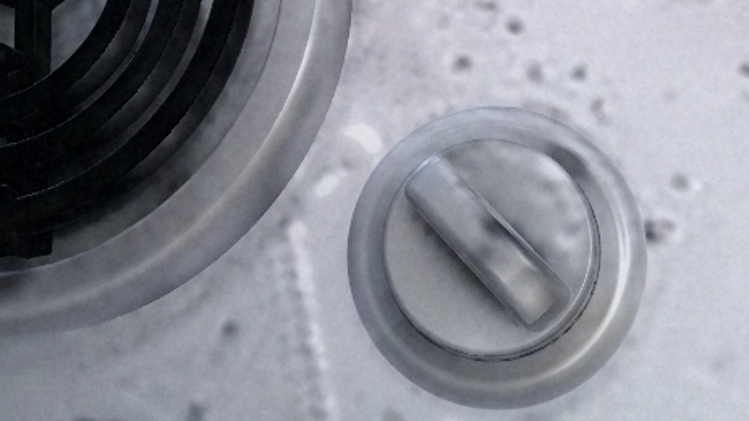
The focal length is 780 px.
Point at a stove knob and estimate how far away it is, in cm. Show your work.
Pixel: (466, 259)
Edge pixels: (490, 138), (490, 359)
Apparent span = 359 - 138 = 221 px
Real span ≈ 3.7 cm
Distance = focal length * real span / apparent span = 780 * 3.7 / 221 = 13.1 cm
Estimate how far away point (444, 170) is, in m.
0.131
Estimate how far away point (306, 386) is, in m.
0.143
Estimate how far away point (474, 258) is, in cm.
12.3
